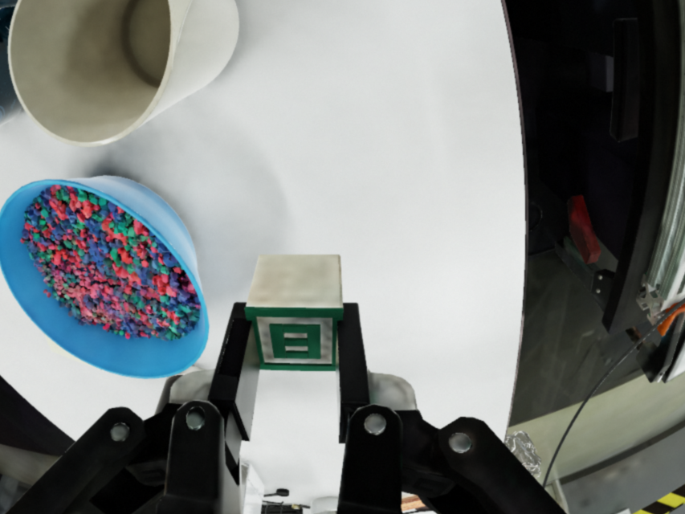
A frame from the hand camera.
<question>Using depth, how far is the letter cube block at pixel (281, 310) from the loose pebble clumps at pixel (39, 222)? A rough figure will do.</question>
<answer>~22 cm.</answer>
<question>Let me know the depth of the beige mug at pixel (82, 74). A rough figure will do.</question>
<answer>~14 cm.</answer>
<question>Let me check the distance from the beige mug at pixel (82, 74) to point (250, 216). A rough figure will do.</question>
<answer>~15 cm.</answer>
